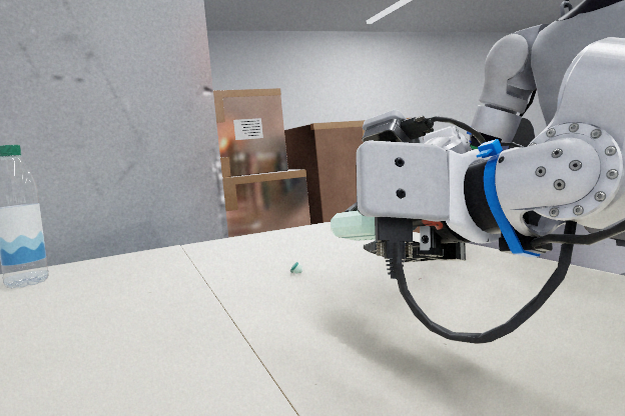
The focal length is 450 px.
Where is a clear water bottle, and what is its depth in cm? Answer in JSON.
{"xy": [9, 189], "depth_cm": 68.8}
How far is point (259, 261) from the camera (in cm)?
71.9
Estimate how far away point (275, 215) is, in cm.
153.8
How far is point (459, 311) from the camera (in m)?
0.426
